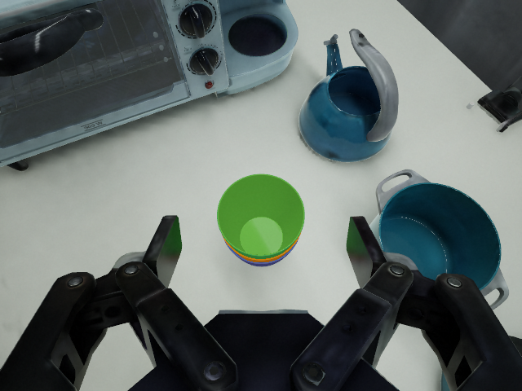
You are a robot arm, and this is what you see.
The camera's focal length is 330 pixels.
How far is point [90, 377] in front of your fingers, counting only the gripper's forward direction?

5.7 centimeters.

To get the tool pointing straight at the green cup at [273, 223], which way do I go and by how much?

1.3 centimeters to the right, 10.7 centimeters down.

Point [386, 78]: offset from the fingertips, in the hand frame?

12.6 centimeters to the right, 4.1 centimeters up, 19.7 centimeters forward.

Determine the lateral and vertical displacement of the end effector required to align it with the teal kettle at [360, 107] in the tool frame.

14.0 centimeters to the right, 1.8 centimeters down.

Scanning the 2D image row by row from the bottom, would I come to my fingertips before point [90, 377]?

No.

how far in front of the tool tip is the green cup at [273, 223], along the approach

15.6 centimeters.

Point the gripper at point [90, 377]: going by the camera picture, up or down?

Down.

